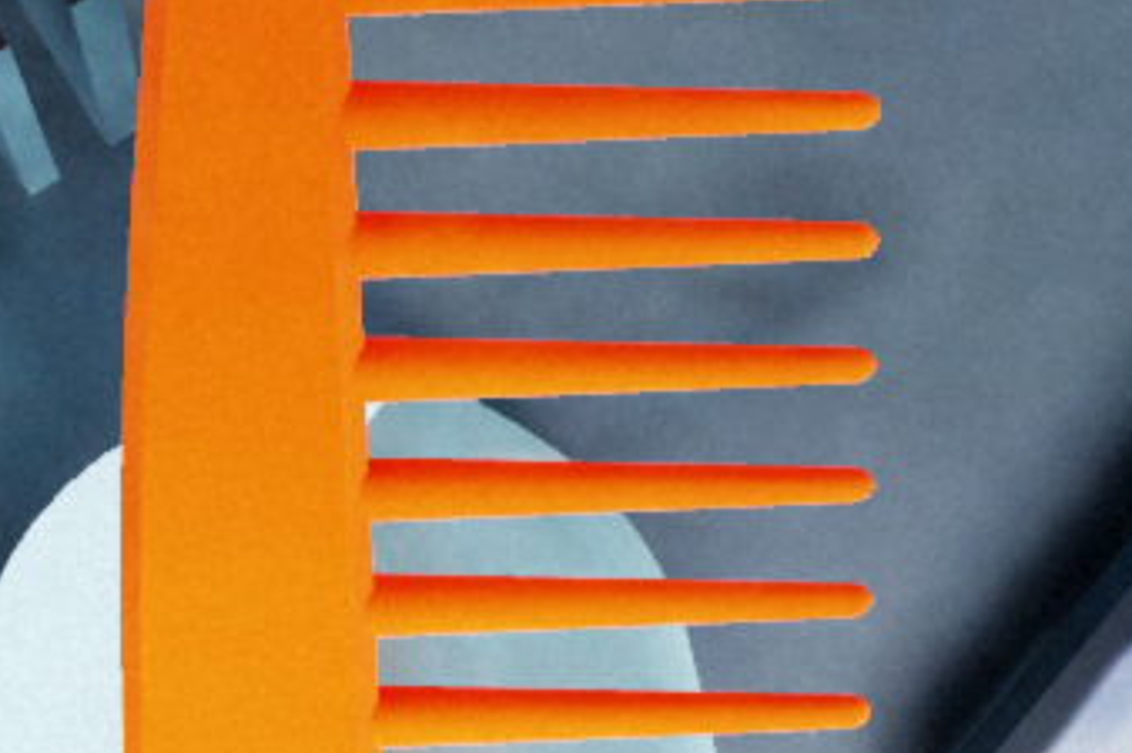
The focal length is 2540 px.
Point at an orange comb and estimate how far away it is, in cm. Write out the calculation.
Pixel: (256, 644)
Endpoints: (120, 579), (867, 590)
Apparent span = sqrt((867 - 120)**2 + (590 - 579)**2) = 747 px
Physical span ~ 4.0 cm
Distance from the camera = focal length * physical span / apparent span = 2540 * 4.0 / 747 = 13.6 cm
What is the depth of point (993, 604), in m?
0.233
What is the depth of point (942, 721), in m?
0.238
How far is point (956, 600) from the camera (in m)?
0.233
